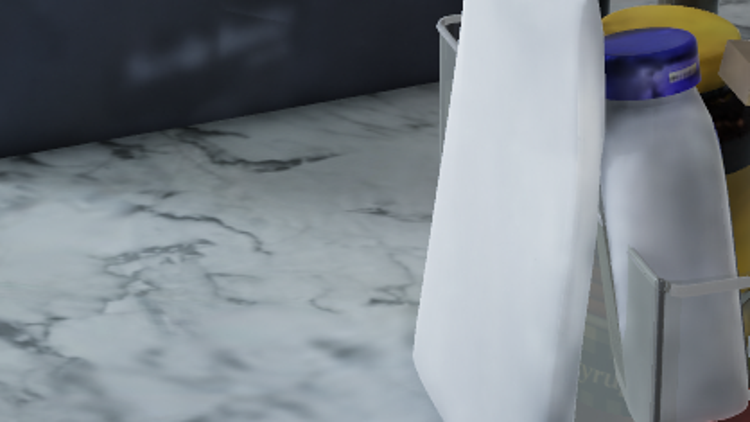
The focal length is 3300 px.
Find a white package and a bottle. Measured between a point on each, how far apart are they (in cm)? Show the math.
White package: at (537, 275), depth ≈ 119.7 cm
Bottle: at (666, 146), depth ≈ 115.4 cm
Gap across the image ≈ 6.4 cm
Depth gap = 119.7 - 115.4 = 4.3 cm
Distance = sqrt(gap across the image^2 + depth gap^2) = sqrt(6.4^2 + 4.3^2) = 7.7 cm
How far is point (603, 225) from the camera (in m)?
1.18
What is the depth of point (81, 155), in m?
1.53
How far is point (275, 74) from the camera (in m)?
1.56
